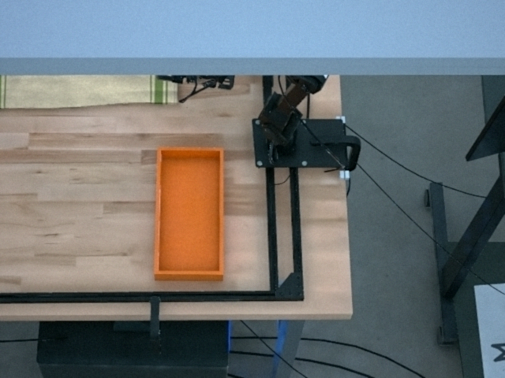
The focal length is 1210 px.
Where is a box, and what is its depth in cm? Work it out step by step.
Pixel: (188, 222)
Edge pixels: (155, 214), (223, 214)
Apparent size = 223 - 155 = 68 px
Actual size: about 15.2 cm
Depth = focal length * actual size / apparent size = 1210 * 15.2 / 68 = 270.5 cm
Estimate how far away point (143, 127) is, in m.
2.849
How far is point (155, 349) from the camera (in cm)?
267.7
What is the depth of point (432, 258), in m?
3.645
